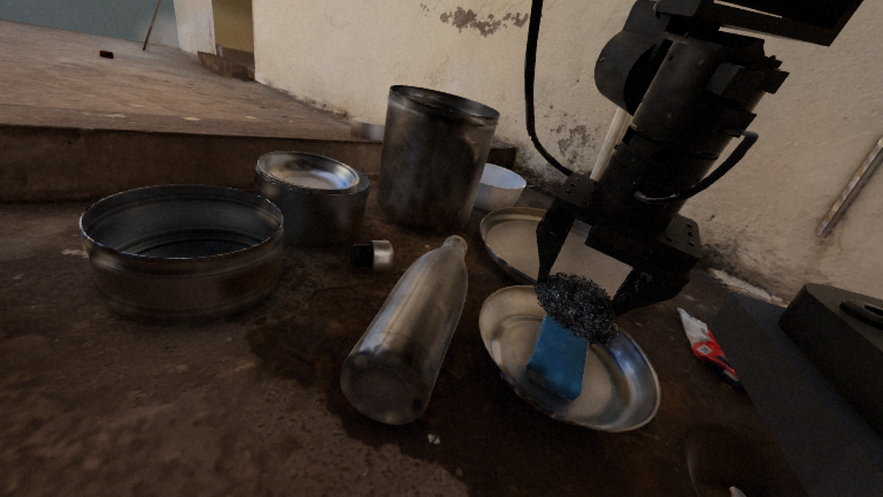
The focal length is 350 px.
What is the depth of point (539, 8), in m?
0.166
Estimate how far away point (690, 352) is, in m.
0.427
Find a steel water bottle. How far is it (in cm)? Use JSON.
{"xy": [382, 354], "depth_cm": 22.4}
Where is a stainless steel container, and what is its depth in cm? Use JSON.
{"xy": [207, 241], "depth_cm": 39.2}
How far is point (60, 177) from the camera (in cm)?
38.6
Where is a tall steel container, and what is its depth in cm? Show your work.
Position in the image: (431, 185)
Endpoints: (381, 148), (482, 173)
Span in pixels = √((482 - 381)² + (173 - 148)²) = 104 px
Physical span ≈ 15.9 cm
Depth = focal length · physical span / span in pixels = 350 · 15.9 / 104 = 53.5 cm
